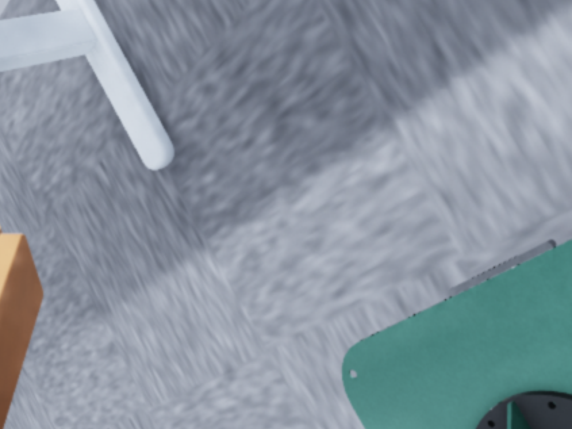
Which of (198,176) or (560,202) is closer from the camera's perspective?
(560,202)

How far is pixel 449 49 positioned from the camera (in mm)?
1103

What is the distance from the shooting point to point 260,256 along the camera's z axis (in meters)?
1.51

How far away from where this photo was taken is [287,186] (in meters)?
1.40

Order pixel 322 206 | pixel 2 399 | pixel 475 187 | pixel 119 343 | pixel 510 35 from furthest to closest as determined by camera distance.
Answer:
1. pixel 119 343
2. pixel 322 206
3. pixel 475 187
4. pixel 510 35
5. pixel 2 399

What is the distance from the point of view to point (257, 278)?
5.020 feet

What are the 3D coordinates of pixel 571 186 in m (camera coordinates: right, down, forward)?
(0.368, -0.037, 1.045)

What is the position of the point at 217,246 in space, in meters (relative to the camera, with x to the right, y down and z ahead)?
(-0.134, 0.063, 1.584)

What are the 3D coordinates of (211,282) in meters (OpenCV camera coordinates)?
(-0.148, 0.135, 1.631)

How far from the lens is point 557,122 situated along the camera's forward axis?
3.381ft

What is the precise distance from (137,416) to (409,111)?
1176mm

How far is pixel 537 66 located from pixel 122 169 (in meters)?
0.97

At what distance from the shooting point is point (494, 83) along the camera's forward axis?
1.07 meters

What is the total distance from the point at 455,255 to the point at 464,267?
2.2 centimetres

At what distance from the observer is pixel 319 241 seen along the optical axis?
4.554ft

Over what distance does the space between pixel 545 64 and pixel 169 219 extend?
879 mm

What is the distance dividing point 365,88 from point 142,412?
1112 mm

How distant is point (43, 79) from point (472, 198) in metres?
1.08

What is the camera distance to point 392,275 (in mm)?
1300

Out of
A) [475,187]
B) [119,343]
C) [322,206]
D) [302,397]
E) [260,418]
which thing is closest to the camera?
[475,187]

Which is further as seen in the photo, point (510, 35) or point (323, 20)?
point (323, 20)

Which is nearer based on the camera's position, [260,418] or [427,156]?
[427,156]

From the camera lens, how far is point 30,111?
190.1 cm
